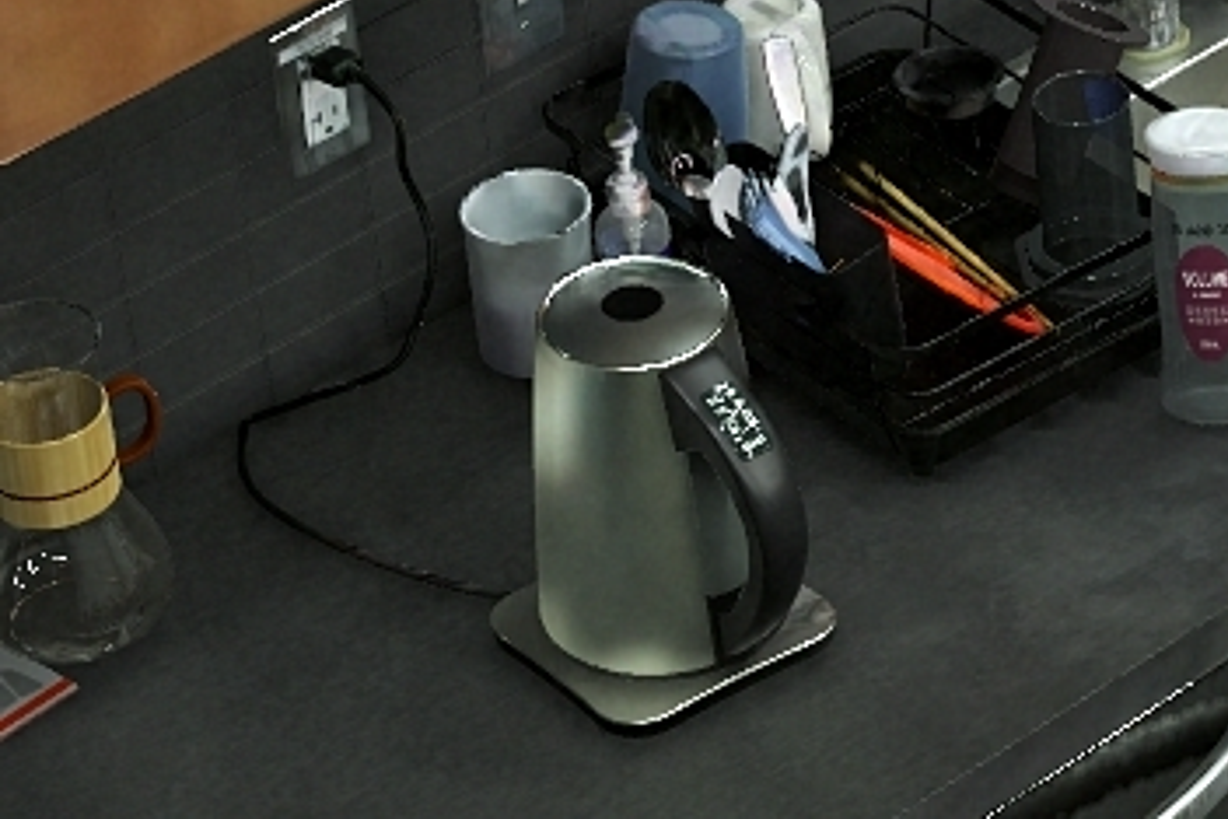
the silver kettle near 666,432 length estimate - 0.26 meters
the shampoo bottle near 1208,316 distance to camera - 4.43 meters
